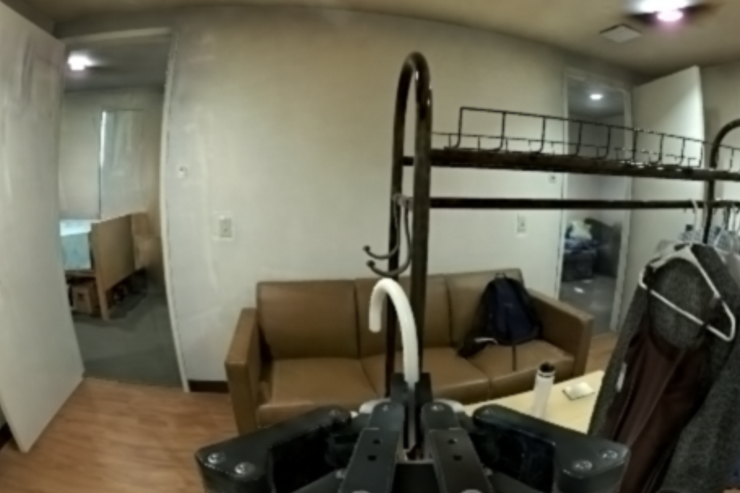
The fingertips will meet the clothes rack at [420, 215] after a gripper-frame move of 0.013m to the right, 0.093m up and 0.237m forward.
